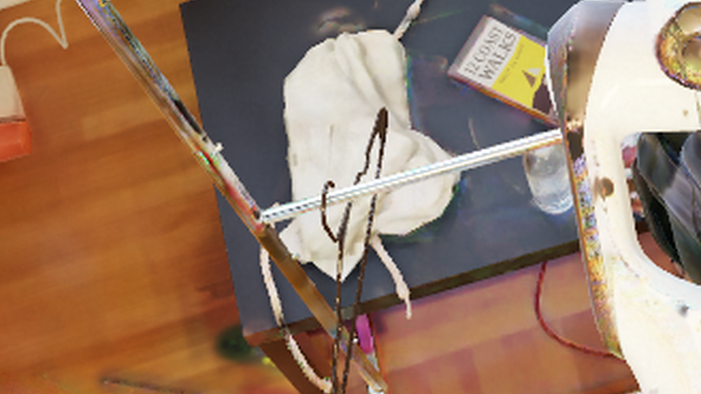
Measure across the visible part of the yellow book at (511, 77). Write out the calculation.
Physical size ≈ 11.1 cm
Edges: (501, 101), (530, 35)
Size in the image = √((530 − 501)² + (101 − 35)²) = 72 px
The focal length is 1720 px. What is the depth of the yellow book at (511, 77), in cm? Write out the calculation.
Depth = focal length × physical size ÷ size in the image = 1720 × 11.1 ÷ 72 = 265.2 cm
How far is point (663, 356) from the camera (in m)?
1.161
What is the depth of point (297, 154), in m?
2.493
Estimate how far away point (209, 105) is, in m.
2.588
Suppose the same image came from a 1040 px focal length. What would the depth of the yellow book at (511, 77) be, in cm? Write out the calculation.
Depth = focal length × physical size ÷ size in the image = 1040 × 11.1 ÷ 72 = 160.3 cm
